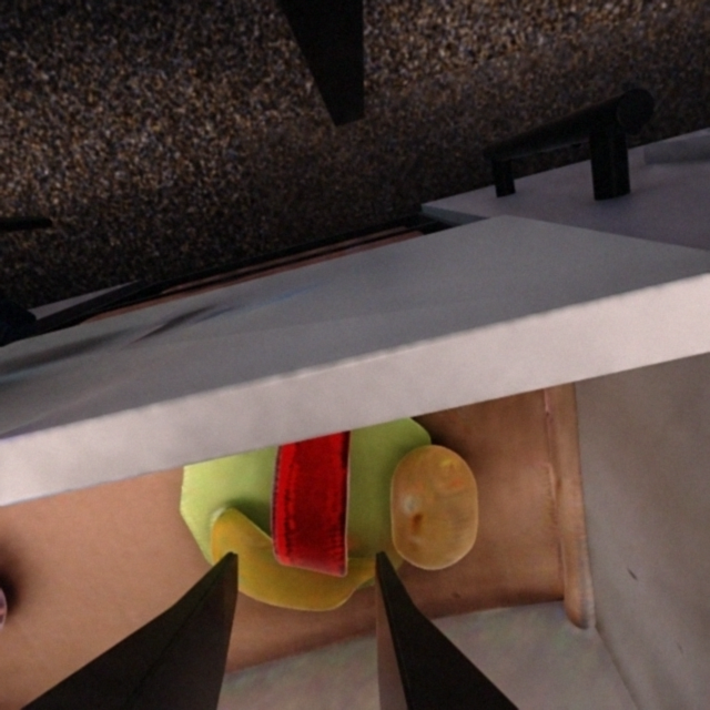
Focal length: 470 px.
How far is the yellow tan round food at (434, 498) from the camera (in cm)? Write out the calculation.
True span ≈ 4.0 cm
Opposite edges: (434, 445), (434, 569)
Apparent span = 569 - 445 = 124 px
Distance = focal length * true span / apparent span = 470 * 4.0 / 124 = 15.2 cm
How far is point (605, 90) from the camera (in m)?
0.52
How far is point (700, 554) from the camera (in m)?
0.10
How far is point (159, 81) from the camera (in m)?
0.53
